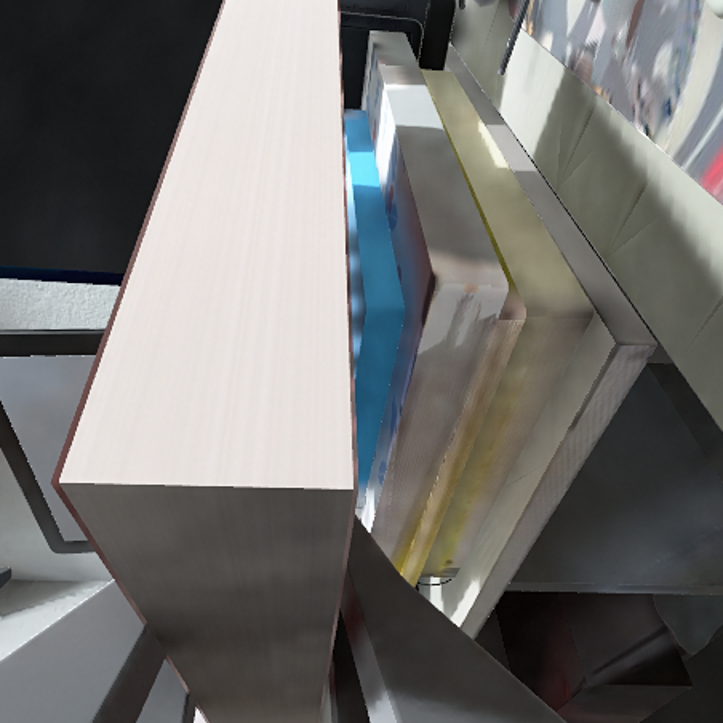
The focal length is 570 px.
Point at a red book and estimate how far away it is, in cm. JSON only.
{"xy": [159, 456], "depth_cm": 4.3}
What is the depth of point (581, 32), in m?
0.223
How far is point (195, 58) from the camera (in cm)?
28.6
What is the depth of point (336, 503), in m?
0.043
